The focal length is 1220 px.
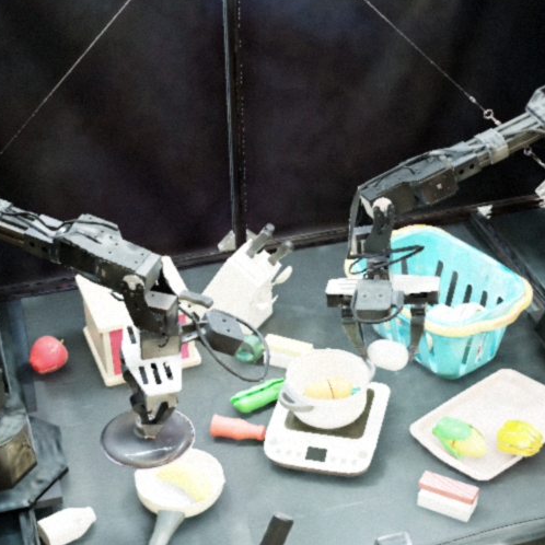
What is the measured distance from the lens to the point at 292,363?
5.668 feet

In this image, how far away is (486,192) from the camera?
87.50 inches

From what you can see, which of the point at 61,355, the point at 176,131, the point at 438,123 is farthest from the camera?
the point at 438,123

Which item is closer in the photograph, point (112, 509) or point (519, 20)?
point (112, 509)

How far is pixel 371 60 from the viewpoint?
6.594 ft

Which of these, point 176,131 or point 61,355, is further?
point 176,131

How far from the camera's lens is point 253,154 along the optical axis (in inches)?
80.42

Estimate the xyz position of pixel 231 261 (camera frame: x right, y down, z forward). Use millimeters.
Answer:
(-63, -18, 1876)

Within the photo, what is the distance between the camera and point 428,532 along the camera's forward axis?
5.178 ft

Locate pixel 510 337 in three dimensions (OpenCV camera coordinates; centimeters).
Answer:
(37.5, 10.3, 192.0)

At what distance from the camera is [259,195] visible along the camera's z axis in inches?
82.25

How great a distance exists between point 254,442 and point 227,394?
0.379 ft

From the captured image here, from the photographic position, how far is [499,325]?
5.706 feet

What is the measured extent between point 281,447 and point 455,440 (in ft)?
0.788

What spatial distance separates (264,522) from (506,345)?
529 mm

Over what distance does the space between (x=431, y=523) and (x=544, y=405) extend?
298 mm

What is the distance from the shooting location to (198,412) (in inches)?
70.41
